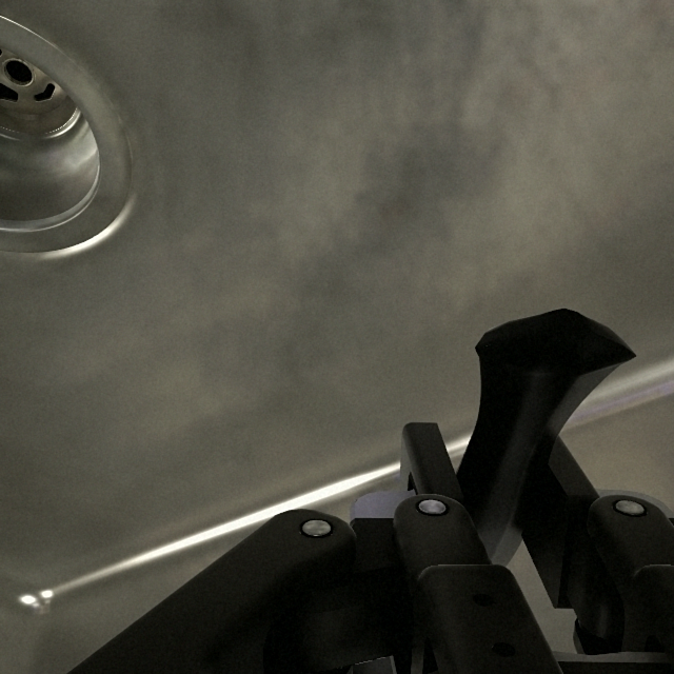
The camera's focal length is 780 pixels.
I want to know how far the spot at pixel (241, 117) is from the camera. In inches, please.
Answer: The camera is 11.0 inches from the spot at pixel (241, 117).
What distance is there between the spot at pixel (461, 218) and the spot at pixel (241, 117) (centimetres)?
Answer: That's roughly 9.5 centimetres.
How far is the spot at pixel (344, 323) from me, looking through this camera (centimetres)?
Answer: 35.8 centimetres or so.
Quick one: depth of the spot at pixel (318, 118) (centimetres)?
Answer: 27.7 centimetres, roughly.
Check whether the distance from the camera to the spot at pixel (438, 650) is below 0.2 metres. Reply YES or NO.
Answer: YES
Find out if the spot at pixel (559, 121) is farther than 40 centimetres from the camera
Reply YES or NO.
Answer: NO
